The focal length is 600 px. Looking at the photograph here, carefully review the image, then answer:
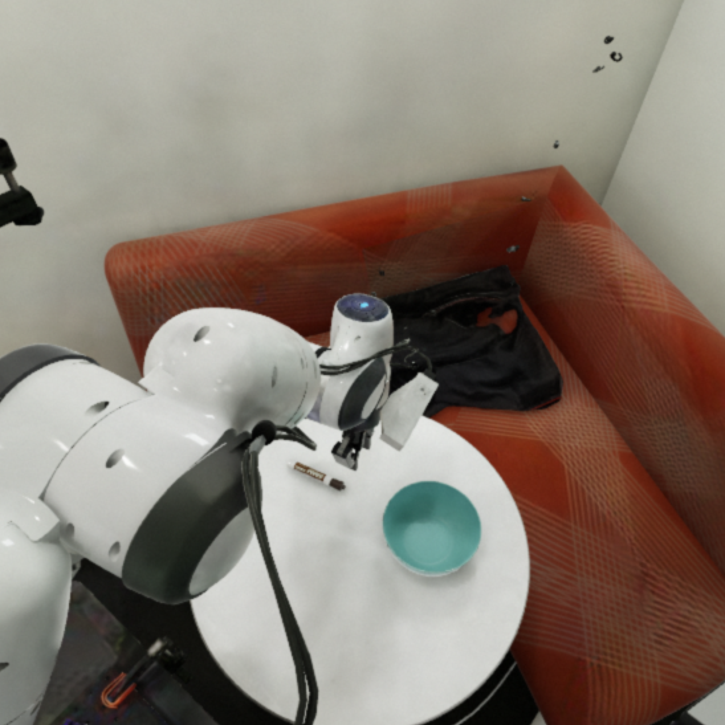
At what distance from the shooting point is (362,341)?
0.76 metres

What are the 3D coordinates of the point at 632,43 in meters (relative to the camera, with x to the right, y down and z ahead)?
(0.695, -0.819, 1.542)

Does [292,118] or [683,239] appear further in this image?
[683,239]

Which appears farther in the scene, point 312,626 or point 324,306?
point 324,306

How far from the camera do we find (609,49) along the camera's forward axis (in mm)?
1535

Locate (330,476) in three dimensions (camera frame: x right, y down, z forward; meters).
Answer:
(-0.061, 0.221, 1.148)

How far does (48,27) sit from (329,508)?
1027 millimetres

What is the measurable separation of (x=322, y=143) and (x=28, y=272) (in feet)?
2.58

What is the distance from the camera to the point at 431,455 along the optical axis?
1.18m

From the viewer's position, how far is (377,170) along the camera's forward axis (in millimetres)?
1593

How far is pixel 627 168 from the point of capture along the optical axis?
1809 millimetres

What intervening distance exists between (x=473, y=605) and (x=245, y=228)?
101.9 cm

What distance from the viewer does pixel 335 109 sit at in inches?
56.34

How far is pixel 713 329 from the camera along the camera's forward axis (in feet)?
4.39

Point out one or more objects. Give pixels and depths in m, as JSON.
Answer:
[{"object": "teal bowl", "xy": [447, 532], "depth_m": 1.077}]

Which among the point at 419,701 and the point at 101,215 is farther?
the point at 101,215

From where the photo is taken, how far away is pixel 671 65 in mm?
1573

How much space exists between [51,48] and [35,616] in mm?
1177
